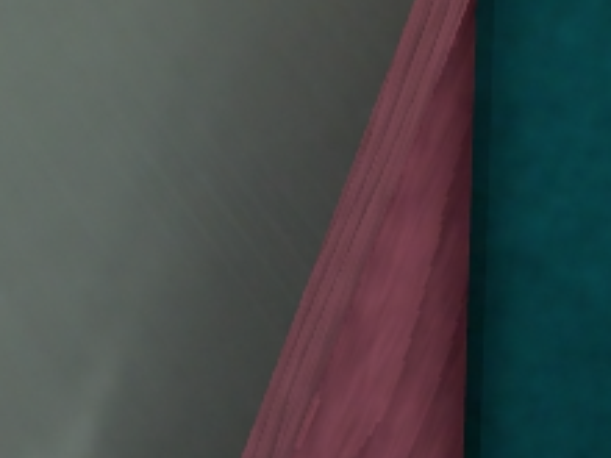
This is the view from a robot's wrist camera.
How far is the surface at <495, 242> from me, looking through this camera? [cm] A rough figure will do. 20 cm.
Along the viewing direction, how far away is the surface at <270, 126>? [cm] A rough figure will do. 28 cm.
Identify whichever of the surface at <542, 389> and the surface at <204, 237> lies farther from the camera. The surface at <204, 237>.
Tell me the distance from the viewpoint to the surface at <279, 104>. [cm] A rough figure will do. 28 cm.
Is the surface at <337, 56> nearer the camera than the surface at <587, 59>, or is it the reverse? The surface at <587, 59>.
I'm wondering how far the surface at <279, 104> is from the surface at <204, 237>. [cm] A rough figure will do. 2 cm.
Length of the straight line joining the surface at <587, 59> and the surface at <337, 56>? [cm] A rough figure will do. 8 cm.
